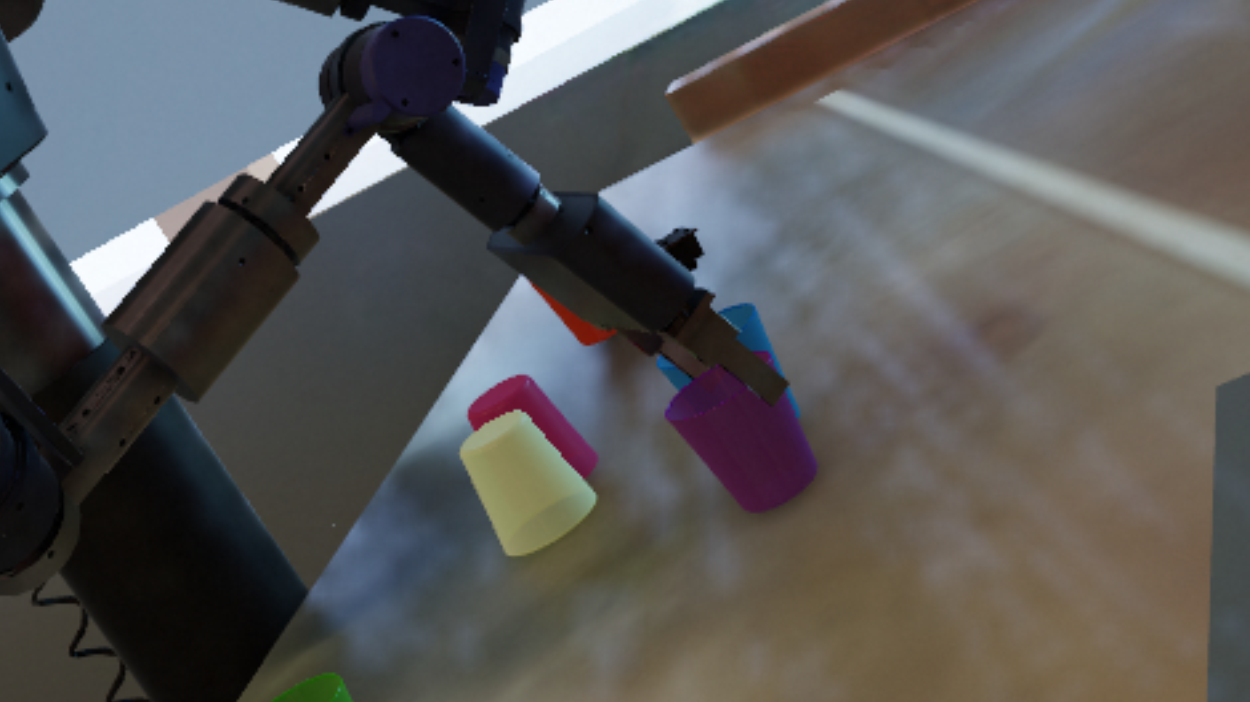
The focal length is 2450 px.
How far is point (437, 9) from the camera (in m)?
2.354
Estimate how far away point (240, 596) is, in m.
1.971
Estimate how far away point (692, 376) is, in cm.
163.3
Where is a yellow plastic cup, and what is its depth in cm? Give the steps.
Location: (527, 479)
Endpoints: (497, 418), (558, 539)
Apparent span = √((558 − 497)² + (539 − 418)²) = 136 px
Actual span ≈ 10.2 cm
Distance from the camera = focal length × actual span / apparent span = 2450 × 10.2 / 136 = 183.8 cm
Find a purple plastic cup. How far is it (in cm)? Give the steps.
Location: (748, 429)
Endpoints: (709, 467), (789, 399)
Apparent span = √((789 − 709)² + (467 − 399)²) = 105 px
Actual span ≈ 6.8 cm
Distance from the camera = focal length × actual span / apparent span = 2450 × 6.8 / 105 = 158.7 cm
